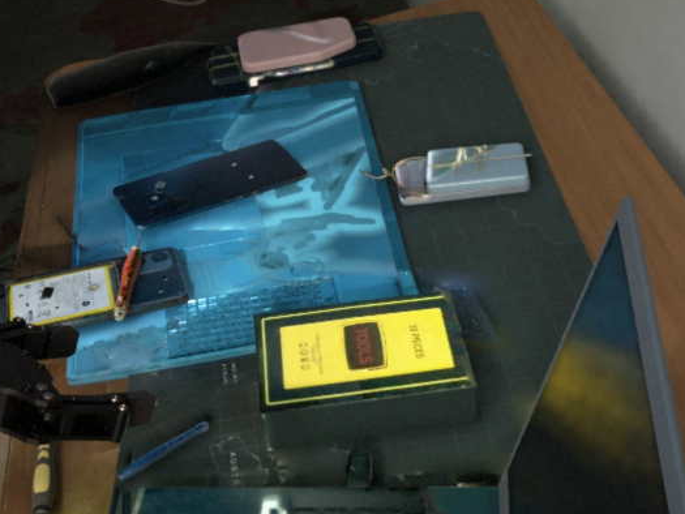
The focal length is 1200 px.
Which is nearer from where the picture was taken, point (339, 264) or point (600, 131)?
point (339, 264)

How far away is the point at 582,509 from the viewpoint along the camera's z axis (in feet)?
1.89

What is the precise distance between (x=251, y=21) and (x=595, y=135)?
120.5 centimetres

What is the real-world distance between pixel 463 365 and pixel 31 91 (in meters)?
1.45

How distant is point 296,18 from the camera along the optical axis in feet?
7.30

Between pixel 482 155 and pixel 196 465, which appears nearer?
pixel 196 465

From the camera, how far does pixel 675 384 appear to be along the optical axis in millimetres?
856

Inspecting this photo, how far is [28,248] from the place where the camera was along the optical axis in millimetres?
1073

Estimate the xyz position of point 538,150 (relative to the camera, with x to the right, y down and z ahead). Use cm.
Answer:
(18.2, -9.9, 111.9)

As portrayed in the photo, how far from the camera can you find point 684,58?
117.5 cm

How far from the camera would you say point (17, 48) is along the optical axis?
7.320 feet

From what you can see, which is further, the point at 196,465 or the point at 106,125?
the point at 106,125

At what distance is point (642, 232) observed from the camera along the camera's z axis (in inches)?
39.55

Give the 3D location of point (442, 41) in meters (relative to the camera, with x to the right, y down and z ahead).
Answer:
(0.110, -0.236, 1.315)

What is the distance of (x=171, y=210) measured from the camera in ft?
3.53

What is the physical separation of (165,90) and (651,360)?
85.6 centimetres

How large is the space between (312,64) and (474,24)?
0.20 metres

